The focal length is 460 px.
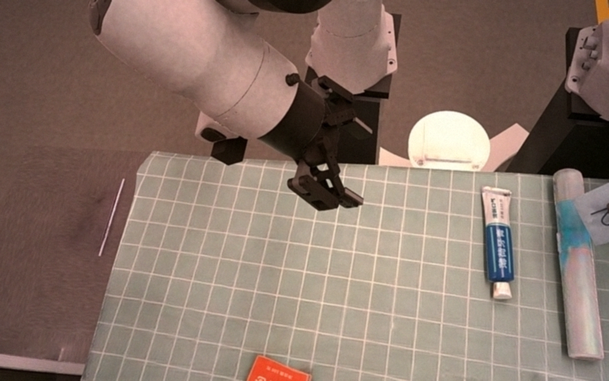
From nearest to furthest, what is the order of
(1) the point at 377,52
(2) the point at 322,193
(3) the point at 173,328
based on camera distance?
(2) the point at 322,193
(3) the point at 173,328
(1) the point at 377,52

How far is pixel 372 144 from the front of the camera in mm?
1067

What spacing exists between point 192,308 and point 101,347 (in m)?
0.162

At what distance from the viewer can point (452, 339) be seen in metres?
0.718

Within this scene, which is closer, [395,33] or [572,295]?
[572,295]

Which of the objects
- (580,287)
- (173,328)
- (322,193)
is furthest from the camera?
(173,328)

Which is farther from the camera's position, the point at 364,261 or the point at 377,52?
the point at 377,52

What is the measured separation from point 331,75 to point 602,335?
0.624m

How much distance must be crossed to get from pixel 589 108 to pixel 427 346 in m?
0.523

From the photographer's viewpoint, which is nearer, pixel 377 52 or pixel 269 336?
pixel 269 336

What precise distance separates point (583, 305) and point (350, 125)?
1.465 ft

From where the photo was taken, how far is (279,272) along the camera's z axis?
2.591ft

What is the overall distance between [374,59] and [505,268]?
0.432m

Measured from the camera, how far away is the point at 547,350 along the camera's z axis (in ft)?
2.288

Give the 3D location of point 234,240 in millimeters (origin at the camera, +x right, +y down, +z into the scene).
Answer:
(-124, 90, 823)

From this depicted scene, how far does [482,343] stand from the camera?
71.1 centimetres

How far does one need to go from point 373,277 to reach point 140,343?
401 millimetres

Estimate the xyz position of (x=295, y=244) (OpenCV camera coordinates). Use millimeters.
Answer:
(-15, 95, 808)

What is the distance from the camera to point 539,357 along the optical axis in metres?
0.695

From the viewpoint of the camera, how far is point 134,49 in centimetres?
35.1

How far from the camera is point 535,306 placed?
2.379ft

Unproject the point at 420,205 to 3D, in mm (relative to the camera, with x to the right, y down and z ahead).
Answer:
(205, 27, 814)

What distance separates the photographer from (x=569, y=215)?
738 mm
